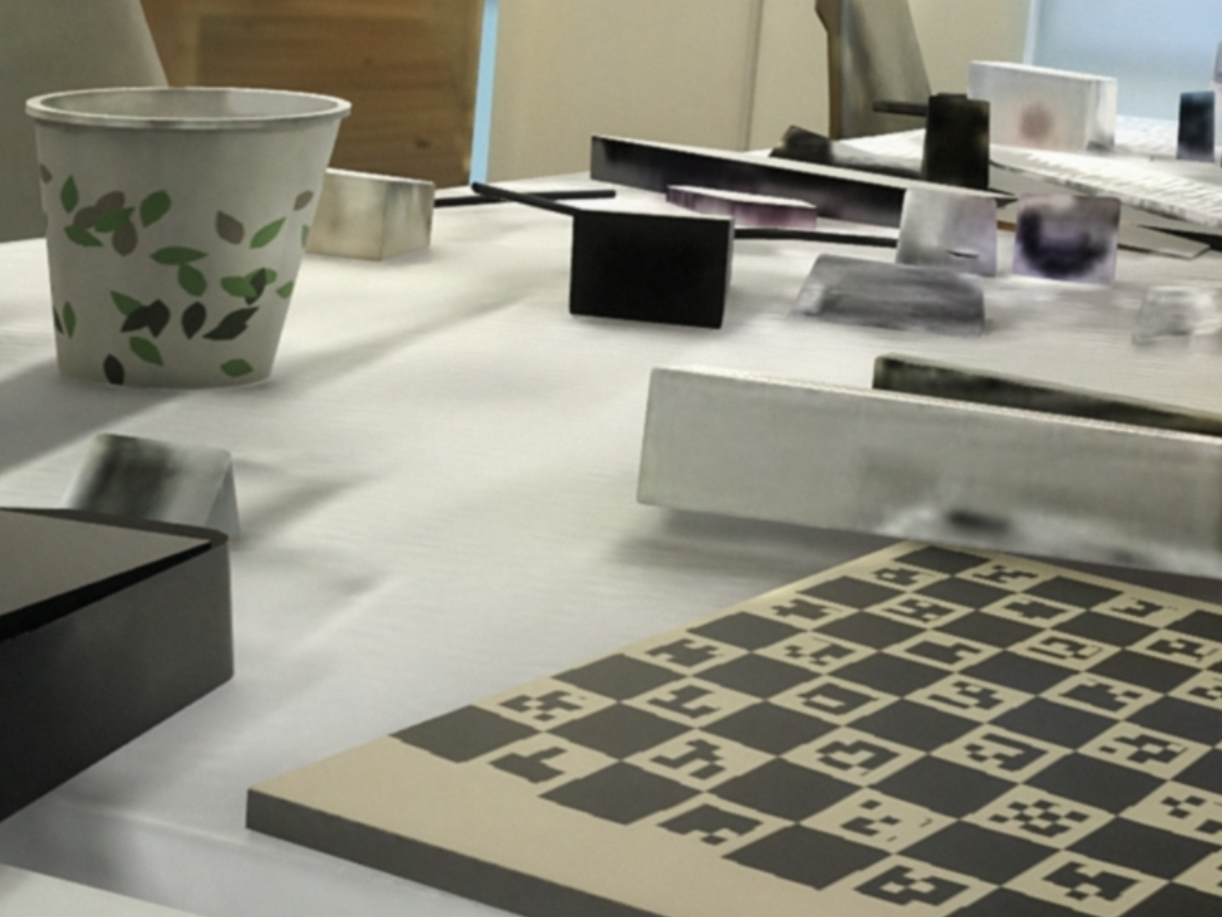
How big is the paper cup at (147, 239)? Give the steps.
Real size ≈ 8.0 cm
Endpoints: (46, 239), (308, 239)
Size in the image = 308 - 46 = 262 px
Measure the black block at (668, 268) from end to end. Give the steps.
Real size ≈ 6.6 cm
Endpoints: (571, 262), (731, 273)
Size in the image = √((731 - 571)² + (273 - 262)²) = 160 px
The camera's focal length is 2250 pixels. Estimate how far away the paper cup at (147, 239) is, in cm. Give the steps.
Depth = focal length · real size / size in the image = 2250 · 8.0 / 262 = 68.7 cm
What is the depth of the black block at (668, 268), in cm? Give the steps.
Depth = focal length · real size / size in the image = 2250 · 6.6 / 160 = 92.8 cm
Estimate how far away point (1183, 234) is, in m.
1.441
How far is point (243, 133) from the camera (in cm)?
68.3
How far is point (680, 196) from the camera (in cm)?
139.1
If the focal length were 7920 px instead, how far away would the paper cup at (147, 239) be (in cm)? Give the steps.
Depth = focal length · real size / size in the image = 7920 · 8.0 / 262 = 241.8 cm
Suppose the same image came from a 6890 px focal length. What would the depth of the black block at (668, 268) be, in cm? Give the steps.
Depth = focal length · real size / size in the image = 6890 · 6.6 / 160 = 284.2 cm
